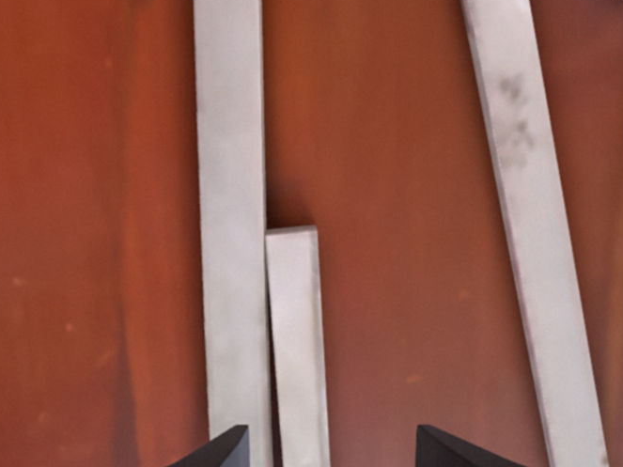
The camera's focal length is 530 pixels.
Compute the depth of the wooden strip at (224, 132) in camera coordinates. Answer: Roughly 13.3 cm
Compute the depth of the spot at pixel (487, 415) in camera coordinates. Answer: Roughly 16.1 cm
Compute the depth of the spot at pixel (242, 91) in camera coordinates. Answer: Roughly 13.1 cm
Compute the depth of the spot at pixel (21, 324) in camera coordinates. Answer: Roughly 14.9 cm
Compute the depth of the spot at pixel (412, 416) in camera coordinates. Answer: Roughly 16.0 cm
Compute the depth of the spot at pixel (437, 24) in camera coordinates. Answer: Roughly 13.7 cm
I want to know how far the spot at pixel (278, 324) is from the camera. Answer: Roughly 14.5 cm
